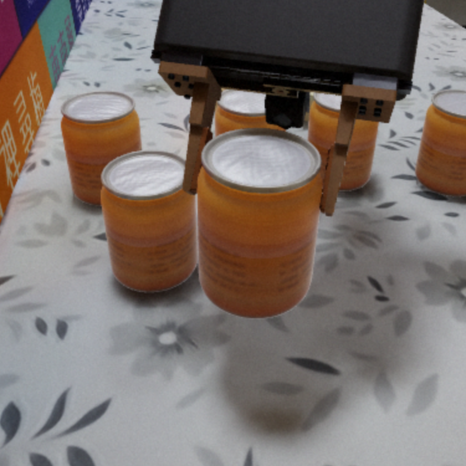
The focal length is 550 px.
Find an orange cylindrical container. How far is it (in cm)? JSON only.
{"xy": [148, 205], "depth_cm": 36.2}
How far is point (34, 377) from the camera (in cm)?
33.9
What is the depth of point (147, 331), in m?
0.373
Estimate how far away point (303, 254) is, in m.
0.285
